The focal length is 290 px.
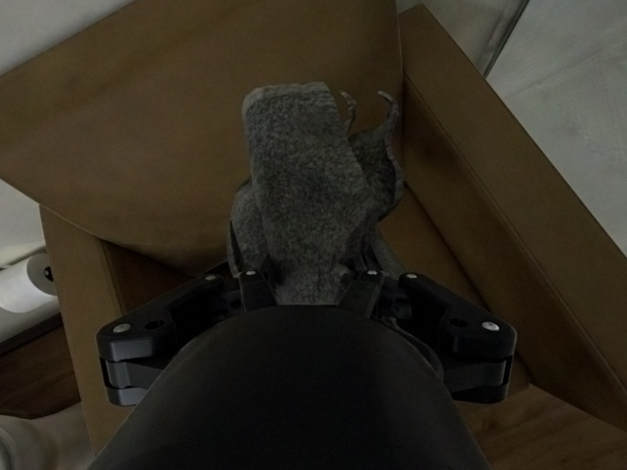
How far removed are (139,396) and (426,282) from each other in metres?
0.120

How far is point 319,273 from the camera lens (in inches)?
6.54

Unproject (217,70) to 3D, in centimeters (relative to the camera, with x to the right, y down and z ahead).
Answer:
(-11.9, -20.6, 36.8)

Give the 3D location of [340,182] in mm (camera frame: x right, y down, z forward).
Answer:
(16, -31, 173)

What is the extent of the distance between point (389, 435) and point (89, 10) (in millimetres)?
540

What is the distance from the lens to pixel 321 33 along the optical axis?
1.218 ft

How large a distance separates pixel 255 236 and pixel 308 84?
0.109 meters

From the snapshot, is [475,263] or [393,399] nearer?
[393,399]

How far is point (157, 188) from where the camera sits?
1.446 feet

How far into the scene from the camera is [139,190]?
1.428 ft

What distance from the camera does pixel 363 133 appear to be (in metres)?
0.263

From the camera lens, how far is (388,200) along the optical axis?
221mm

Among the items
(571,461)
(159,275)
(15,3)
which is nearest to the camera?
(15,3)

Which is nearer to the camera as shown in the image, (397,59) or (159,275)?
(397,59)

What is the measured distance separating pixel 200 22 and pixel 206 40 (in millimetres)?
21

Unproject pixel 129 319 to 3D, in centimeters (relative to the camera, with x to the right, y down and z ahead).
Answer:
(-6.4, 3.0, 10.4)

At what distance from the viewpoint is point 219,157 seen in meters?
0.434

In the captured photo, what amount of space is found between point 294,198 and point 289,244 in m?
0.027

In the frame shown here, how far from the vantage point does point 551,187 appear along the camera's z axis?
15.12 inches

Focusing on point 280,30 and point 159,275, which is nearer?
point 280,30

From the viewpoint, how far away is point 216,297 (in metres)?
0.140

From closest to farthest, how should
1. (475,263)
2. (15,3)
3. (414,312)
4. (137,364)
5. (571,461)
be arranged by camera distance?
(137,364) → (414,312) → (15,3) → (475,263) → (571,461)

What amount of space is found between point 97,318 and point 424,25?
0.701m
